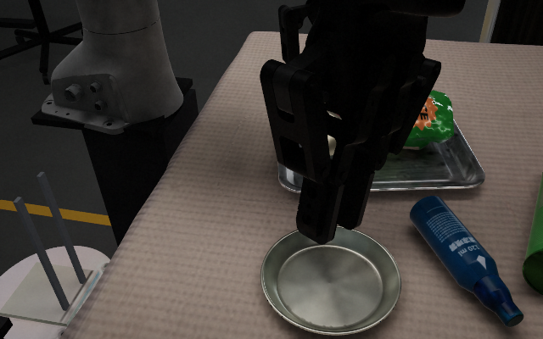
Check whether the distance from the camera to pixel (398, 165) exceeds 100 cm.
Nope.
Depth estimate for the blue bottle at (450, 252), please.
49.5 cm.
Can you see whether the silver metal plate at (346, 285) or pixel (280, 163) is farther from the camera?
The silver metal plate at (346, 285).
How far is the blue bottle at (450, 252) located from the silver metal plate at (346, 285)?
10.9 cm.
